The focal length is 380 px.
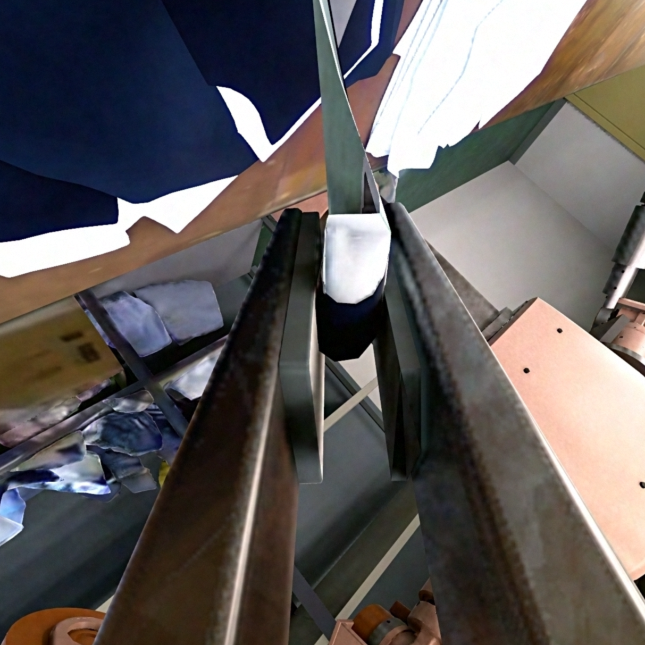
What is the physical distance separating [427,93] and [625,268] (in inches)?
23.33

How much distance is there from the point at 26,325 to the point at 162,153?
142.7 cm

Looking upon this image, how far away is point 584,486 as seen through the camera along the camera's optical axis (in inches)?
17.49

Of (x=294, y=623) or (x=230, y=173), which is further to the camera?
(x=294, y=623)

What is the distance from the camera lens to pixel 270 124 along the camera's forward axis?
32.7cm

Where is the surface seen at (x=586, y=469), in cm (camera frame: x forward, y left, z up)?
(45.3, -31.4, -17.5)

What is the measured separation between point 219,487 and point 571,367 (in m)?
0.617

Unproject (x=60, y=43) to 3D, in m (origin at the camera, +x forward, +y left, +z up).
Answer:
(0.173, 0.115, 0.123)

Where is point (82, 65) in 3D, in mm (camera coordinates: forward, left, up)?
(185, 113, 121)

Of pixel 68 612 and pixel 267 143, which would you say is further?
pixel 267 143

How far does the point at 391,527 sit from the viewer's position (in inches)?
59.02

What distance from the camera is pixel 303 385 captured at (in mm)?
39

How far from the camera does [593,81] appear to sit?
3.331ft

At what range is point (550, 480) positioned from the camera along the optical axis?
0.085 ft

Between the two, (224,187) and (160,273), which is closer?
(224,187)

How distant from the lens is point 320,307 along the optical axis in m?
0.049

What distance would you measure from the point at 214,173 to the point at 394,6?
0.210 meters

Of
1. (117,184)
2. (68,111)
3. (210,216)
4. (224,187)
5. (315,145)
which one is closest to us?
(68,111)

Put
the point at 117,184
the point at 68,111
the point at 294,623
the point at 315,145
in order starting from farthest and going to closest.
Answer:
the point at 294,623 > the point at 315,145 > the point at 117,184 > the point at 68,111

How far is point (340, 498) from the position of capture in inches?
73.23

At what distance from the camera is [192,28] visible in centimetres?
22.4

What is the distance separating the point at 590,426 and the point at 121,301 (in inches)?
64.11

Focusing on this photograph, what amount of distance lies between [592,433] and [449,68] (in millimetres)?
478
